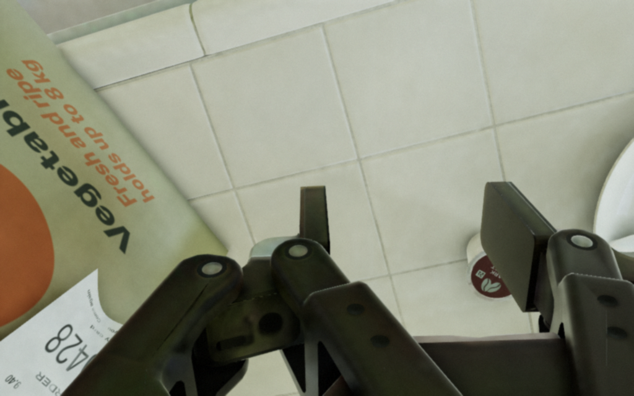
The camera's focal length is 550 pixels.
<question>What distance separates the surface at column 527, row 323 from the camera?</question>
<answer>501 mm</answer>
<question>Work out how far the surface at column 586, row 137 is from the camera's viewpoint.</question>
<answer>433 mm</answer>
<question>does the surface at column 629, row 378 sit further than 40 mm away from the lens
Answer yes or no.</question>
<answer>yes</answer>
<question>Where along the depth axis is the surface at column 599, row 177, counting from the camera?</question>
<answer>444 mm</answer>
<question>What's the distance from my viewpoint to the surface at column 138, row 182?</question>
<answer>441 mm</answer>
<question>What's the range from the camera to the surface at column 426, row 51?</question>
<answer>420 mm</answer>
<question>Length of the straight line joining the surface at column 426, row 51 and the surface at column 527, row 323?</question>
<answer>262 mm</answer>
